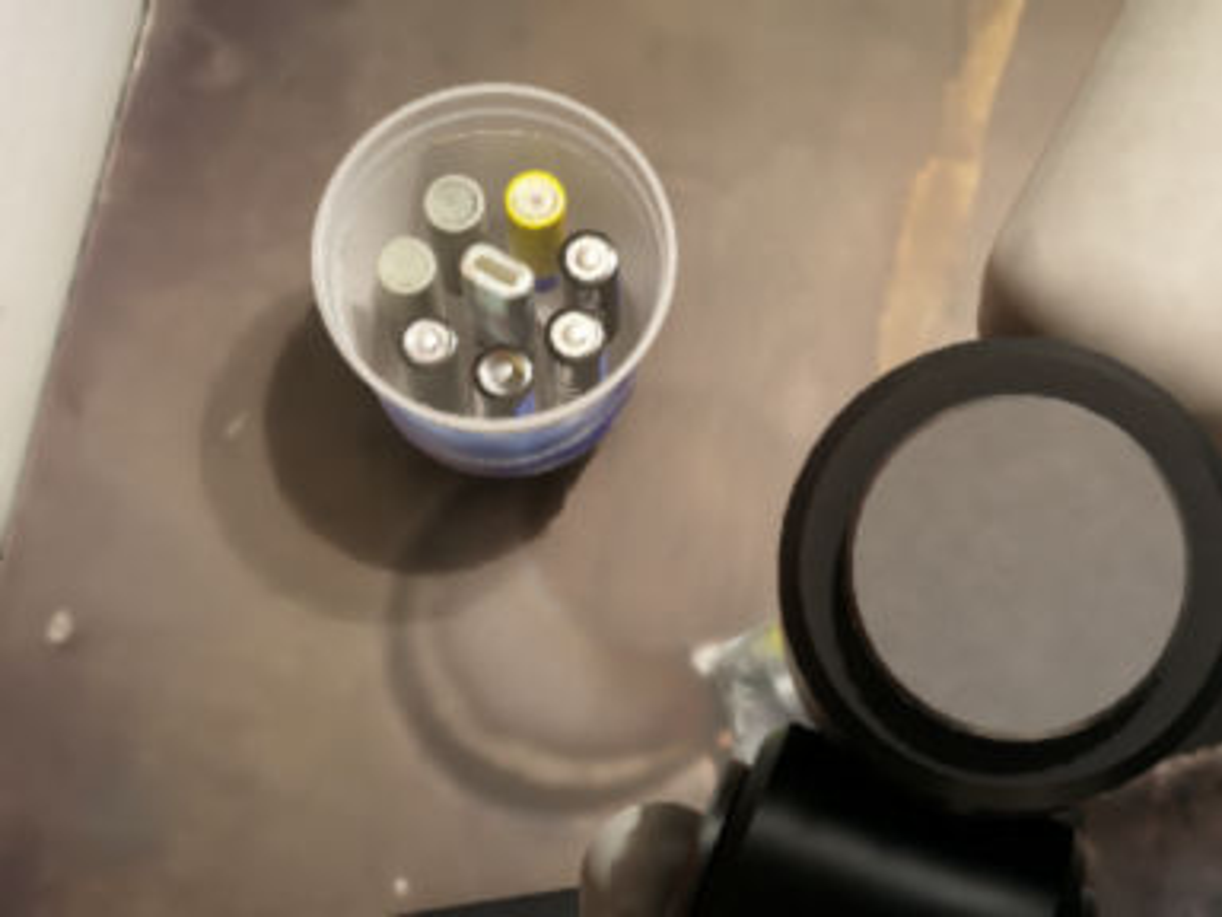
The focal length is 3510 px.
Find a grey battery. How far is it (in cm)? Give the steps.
Location: (428, 339)
Endpoints: (401, 372), (460, 360)
Size in pixels = √((460 − 401)² + (372 − 360)²) = 60 px
Real size ≈ 1.4 cm
Depth = focal length × real size ÷ size in pixels = 3510 × 1.4 ÷ 60 = 81.9 cm
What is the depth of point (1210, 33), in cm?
48.2
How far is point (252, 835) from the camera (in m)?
0.82
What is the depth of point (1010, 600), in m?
0.46
